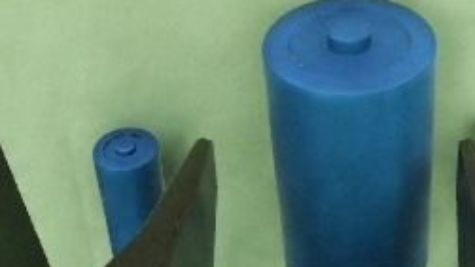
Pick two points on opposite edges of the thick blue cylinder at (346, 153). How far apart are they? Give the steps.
Physical span: about 3.1 cm
Opposite edges: (272, 153), (433, 153)
Span in pixels = 433 - 272 = 161 px
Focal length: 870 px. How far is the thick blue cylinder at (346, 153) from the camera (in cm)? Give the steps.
Depth = focal length * physical span / span in pixels = 870 * 3.1 / 161 = 16.8 cm
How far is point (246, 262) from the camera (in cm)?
22.2
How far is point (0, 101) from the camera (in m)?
0.19
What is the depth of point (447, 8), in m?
0.17
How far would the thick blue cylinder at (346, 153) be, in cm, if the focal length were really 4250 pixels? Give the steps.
Depth = focal length * physical span / span in pixels = 4250 * 3.1 / 161 = 81.8 cm
